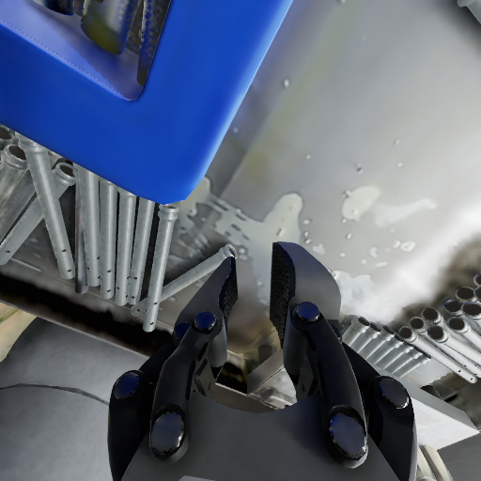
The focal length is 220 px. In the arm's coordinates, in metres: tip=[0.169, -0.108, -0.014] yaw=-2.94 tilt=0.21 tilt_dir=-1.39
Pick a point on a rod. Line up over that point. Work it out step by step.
Rod: at (424, 344)
Spot straight below the gripper: (252, 222)
Error right in the image ≈ 0.174 m
Error up in the image ≈ -0.136 m
Image right, in the arm's axes = (cos(yaw), sin(yaw)) = (cos(-2.94), sin(-2.94)) = (-0.980, -0.200)
Image up, in the arm's axes = (-sin(yaw), cos(yaw)) = (0.200, -0.980)
Move = error right · image right + error up · image up = 0.174 · (-0.980, -0.200) + (-0.136) · (0.200, -0.980) = (-0.198, 0.098) m
Target = tip + move = (0.169, -0.108) + (-0.198, 0.098) = (-0.029, -0.010) m
Length of the move = √((-0.198)² + 0.098²) = 0.221 m
Lined up before moving (within 0.02 m)? 0.221 ≥ 0.02, so no
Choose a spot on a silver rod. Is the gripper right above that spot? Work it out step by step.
Silver rod: at (165, 220)
Spot straight below the gripper: (252, 222)
Error right in the image ≈ -0.067 m
Error up in the image ≈ 0.011 m
Image right, in the arm's axes = (cos(yaw), sin(yaw)) = (cos(-2.94), sin(-2.94)) = (-0.980, -0.200)
Image up, in the arm's axes = (-sin(yaw), cos(yaw)) = (0.200, -0.980)
Move = error right · image right + error up · image up = -0.067 · (-0.980, -0.200) + 0.011 · (0.200, -0.980) = (0.068, 0.003) m
Target = tip + move = (0.169, -0.108) + (0.068, 0.003) = (0.237, -0.105) m
Length of the move = √(0.068² + 0.003²) = 0.068 m
Lined up (within 0.02 m)? 0.068 ≥ 0.02, so no
